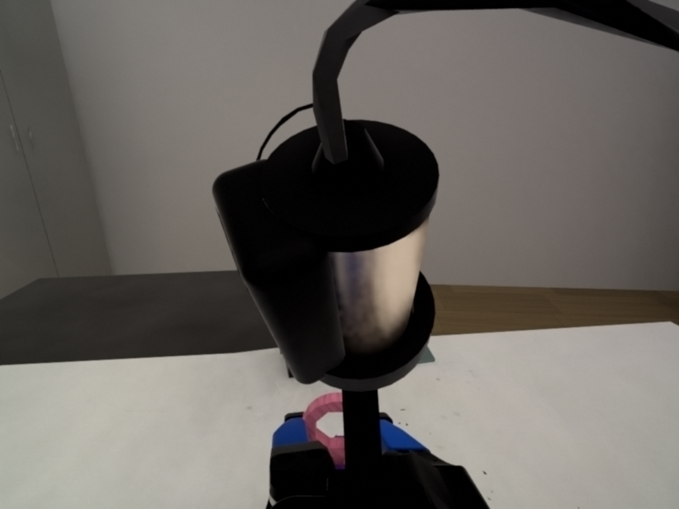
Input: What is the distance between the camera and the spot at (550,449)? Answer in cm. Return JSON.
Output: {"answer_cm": 36.8}
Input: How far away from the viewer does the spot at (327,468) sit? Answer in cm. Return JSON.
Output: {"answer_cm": 10.8}
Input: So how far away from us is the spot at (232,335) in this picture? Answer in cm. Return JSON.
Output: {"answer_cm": 69.1}
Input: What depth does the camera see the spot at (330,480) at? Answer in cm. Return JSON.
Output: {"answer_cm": 9.4}
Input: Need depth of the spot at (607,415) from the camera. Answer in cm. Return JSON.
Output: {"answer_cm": 41.2}
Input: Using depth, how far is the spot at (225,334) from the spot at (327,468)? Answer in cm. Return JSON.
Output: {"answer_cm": 63.5}
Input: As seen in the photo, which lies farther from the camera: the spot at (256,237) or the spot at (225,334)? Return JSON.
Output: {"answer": "spot at (225,334)"}
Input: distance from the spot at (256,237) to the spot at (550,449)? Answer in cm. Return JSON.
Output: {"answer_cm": 44.2}
